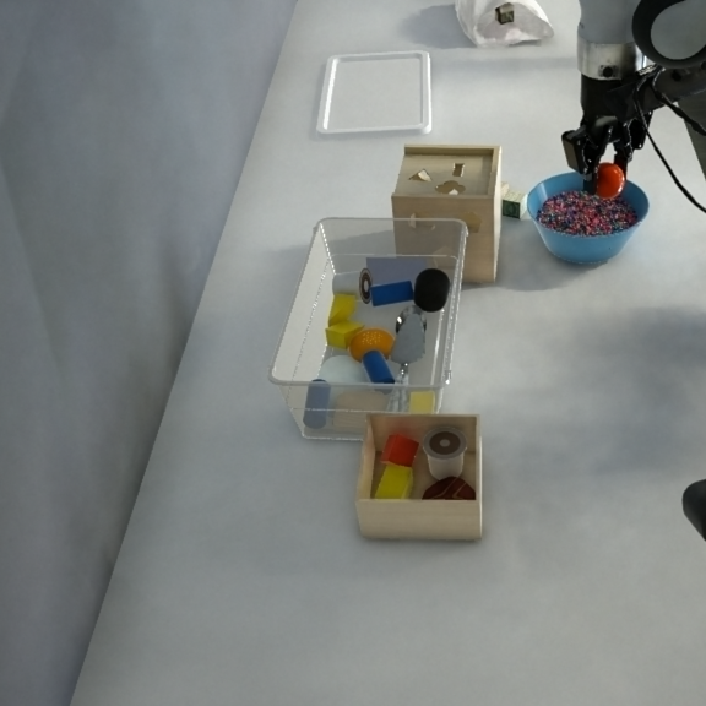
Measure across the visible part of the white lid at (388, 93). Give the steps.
True span ≈ 20.6 cm
Edges: (321, 97), (429, 92)
Span in pixels = √((429 - 321)² + (97 - 92)²) = 108 px
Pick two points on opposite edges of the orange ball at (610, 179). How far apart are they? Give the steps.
True span ≈ 4.8 cm
Edges: (609, 198), (611, 163)
Span in pixels = √((611 - 609)² + (198 - 163)²) = 35 px
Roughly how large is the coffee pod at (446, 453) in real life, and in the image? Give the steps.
True span ≈ 5.6 cm
Edges: (441, 426), (451, 475)
Span in pixels = √((451 - 441)² + (475 - 426)²) = 50 px
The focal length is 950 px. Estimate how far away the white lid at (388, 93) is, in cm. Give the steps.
Distance = focal length × true span / span in pixels = 950 × 20.6 / 108 = 181.2 cm
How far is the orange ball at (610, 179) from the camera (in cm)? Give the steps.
Distance = focal length × true span / span in pixels = 950 × 4.8 / 35 = 130.3 cm
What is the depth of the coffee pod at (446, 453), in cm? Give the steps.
Distance = focal length × true span / span in pixels = 950 × 5.6 / 50 = 106.4 cm
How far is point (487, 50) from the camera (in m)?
1.94
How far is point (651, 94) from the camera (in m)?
1.16
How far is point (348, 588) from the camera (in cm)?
98.9
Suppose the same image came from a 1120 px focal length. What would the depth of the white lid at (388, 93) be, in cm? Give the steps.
Distance = focal length × true span / span in pixels = 1120 × 20.6 / 108 = 213.6 cm
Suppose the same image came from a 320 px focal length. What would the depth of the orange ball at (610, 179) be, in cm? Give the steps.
Distance = focal length × true span / span in pixels = 320 × 4.8 / 35 = 43.9 cm
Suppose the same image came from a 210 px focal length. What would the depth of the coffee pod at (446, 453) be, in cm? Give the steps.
Distance = focal length × true span / span in pixels = 210 × 5.6 / 50 = 23.5 cm
